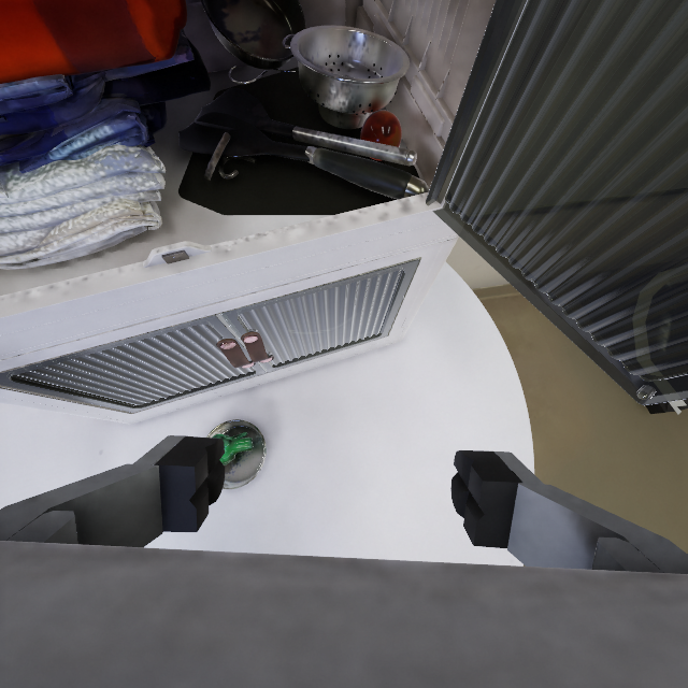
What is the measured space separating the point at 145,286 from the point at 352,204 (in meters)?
0.182

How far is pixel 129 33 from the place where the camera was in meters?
0.161

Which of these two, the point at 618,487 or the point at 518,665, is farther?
the point at 618,487

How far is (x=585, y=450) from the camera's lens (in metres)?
1.174

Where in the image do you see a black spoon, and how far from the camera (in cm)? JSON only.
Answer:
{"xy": [252, 142], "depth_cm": 27.5}

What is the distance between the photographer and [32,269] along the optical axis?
0.248 metres

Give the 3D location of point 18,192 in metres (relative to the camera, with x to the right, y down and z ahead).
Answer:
(-0.206, -0.096, 0.193)

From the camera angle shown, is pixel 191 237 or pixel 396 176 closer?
pixel 396 176

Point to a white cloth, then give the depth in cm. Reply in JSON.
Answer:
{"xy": [84, 202], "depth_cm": 21.1}

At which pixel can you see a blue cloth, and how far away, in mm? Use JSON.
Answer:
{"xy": [139, 109], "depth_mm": 193}

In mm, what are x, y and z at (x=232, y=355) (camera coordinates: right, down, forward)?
(-124, 13, 340)

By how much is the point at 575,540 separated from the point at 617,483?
153.0 cm

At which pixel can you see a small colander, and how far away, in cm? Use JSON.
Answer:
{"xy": [337, 59], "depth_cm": 29.6}

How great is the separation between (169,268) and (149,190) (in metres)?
0.072

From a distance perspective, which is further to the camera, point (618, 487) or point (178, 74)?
point (618, 487)

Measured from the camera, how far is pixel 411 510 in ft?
1.453

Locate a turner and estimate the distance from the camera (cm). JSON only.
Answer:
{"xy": [230, 99], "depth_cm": 30.3}

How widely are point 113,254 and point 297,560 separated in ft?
0.997

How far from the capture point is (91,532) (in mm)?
60

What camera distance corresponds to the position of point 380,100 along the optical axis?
0.854 feet

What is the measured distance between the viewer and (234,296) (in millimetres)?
253

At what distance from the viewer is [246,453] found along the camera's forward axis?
462mm
